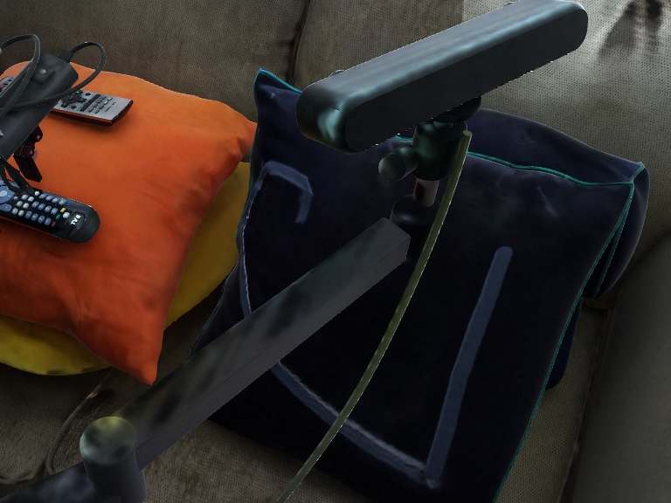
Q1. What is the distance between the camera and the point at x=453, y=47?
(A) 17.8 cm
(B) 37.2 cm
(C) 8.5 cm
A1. (B)

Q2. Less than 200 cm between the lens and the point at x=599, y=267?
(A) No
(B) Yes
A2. (B)

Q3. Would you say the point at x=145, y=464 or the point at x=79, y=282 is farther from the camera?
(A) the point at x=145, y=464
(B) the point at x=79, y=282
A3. (B)

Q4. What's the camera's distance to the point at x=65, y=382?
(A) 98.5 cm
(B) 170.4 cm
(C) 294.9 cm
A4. (A)

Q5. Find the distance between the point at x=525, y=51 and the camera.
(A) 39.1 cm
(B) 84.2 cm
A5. (A)

